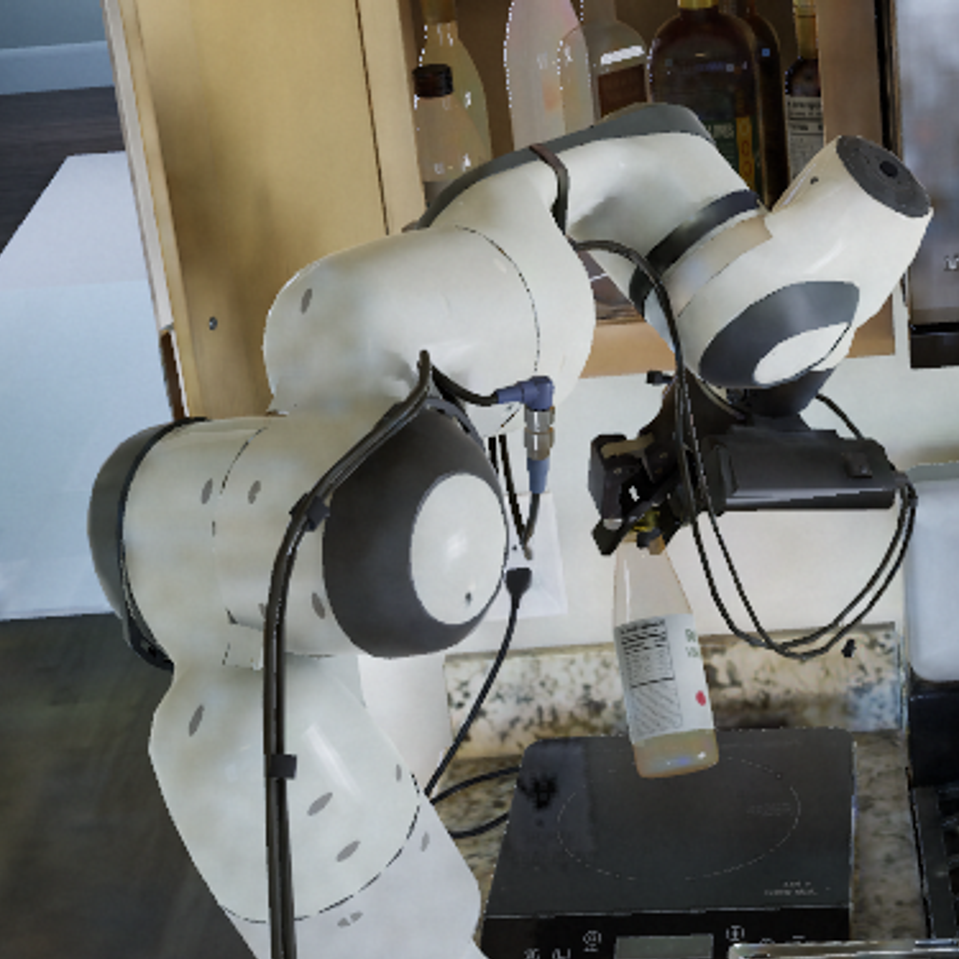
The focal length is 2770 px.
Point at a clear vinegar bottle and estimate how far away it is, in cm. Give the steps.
Location: (663, 681)
Edge pixels: (616, 660), (697, 646)
Span in pixels = √((697 - 616)² + (660 - 646)²) = 82 px
Real span ≈ 5.4 cm
Distance from the camera = focal length × real span / span in pixels = 2770 × 5.4 / 82 = 182.4 cm
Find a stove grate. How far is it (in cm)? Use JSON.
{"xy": [932, 834], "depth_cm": 232.7}
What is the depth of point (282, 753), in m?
1.162
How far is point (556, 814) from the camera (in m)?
2.326
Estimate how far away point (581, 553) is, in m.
2.499
